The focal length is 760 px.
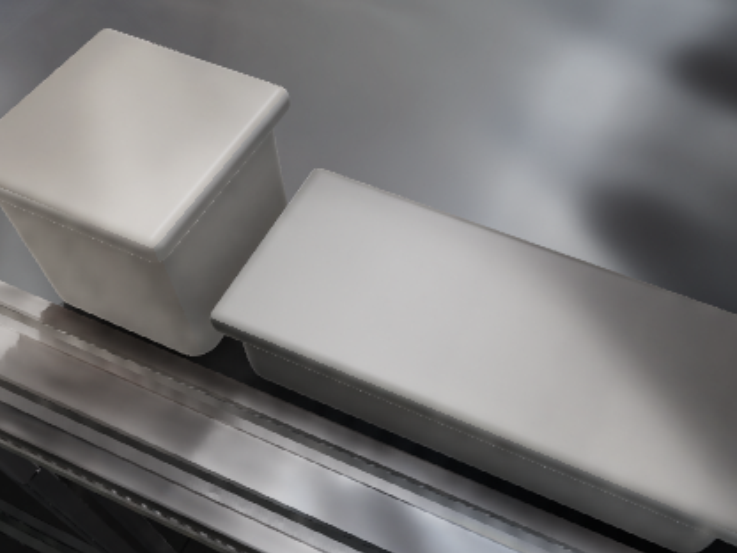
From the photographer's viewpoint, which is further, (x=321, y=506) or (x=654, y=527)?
(x=321, y=506)

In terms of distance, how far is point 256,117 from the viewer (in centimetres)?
30.0

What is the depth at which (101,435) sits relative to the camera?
33.0 centimetres

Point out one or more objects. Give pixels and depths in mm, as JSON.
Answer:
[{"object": "flat white box", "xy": [395, 312], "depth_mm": 294}, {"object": "white tub", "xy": [153, 179], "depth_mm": 282}]

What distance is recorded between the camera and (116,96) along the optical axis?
0.31 m

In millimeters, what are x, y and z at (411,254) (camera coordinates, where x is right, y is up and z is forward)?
(18, 9, 310)

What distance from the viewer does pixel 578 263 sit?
30.4 centimetres

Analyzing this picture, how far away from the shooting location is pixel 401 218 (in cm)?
32.0

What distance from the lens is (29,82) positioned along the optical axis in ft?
1.51

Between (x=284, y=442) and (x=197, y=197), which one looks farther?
(x=284, y=442)

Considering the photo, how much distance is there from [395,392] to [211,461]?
0.09 m

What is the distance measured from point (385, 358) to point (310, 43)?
0.26 m

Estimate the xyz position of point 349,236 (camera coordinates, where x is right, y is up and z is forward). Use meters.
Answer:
(-0.007, 0.016, 0.316)

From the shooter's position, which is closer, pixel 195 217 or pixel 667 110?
pixel 195 217

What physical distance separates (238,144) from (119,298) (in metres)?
0.08

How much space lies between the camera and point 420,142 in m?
0.42

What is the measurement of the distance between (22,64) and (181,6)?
0.331 feet

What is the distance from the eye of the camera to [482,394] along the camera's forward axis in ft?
0.89
